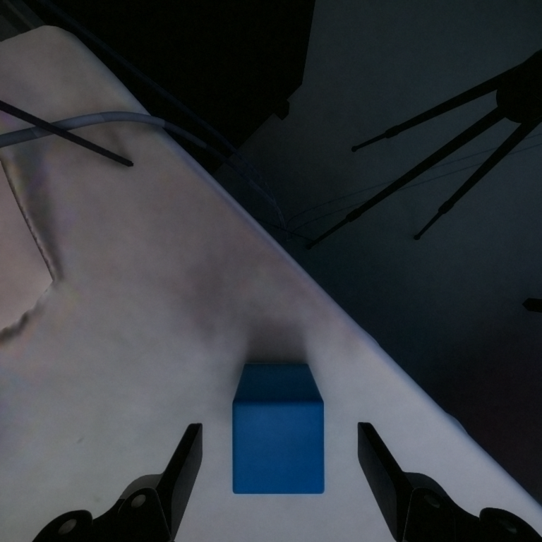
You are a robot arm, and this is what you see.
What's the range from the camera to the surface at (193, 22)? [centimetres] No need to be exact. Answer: 41 cm, roughly.
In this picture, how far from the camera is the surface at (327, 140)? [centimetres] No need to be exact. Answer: Approximately 92 cm.
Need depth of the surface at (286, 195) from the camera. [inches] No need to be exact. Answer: Around 36 in.
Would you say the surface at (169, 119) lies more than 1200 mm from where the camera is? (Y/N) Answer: N
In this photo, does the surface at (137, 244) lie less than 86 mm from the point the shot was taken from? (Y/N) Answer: N
